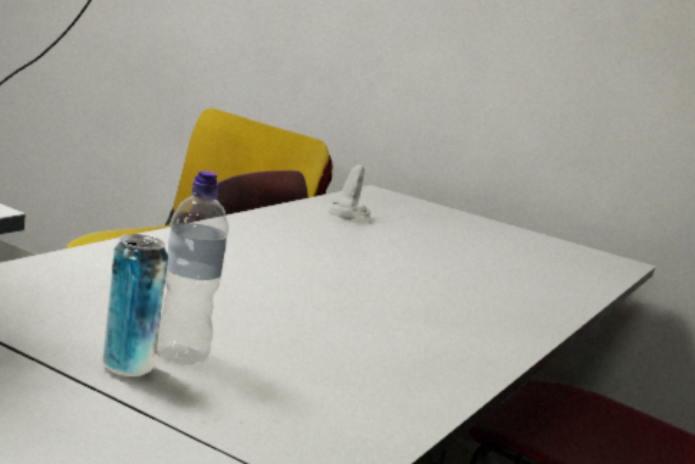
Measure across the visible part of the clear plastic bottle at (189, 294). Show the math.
Real size ≈ 21.4 cm
Edges: (180, 364), (203, 198)
Size in pixels = sqrt((203 - 180)^2 + (364 - 198)^2) = 168 px
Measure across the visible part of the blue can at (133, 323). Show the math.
Real size ≈ 17.3 cm
Edges: (128, 376), (142, 234)
Size in pixels = sqrt((142 - 128)^2 + (376 - 234)^2) = 143 px
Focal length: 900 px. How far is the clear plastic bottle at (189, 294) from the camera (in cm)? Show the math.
Depth = focal length * real size / size in pixels = 900 * 21.4 / 168 = 114.6 cm
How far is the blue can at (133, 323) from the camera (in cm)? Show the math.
Depth = focal length * real size / size in pixels = 900 * 17.3 / 143 = 108.9 cm
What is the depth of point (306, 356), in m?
1.257
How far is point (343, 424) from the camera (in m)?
1.081
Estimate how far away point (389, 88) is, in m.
2.418
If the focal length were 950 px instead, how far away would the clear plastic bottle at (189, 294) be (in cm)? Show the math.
Depth = focal length * real size / size in pixels = 950 * 21.4 / 168 = 121.0 cm
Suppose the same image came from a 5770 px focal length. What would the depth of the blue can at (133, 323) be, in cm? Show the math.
Depth = focal length * real size / size in pixels = 5770 * 17.3 / 143 = 698.0 cm
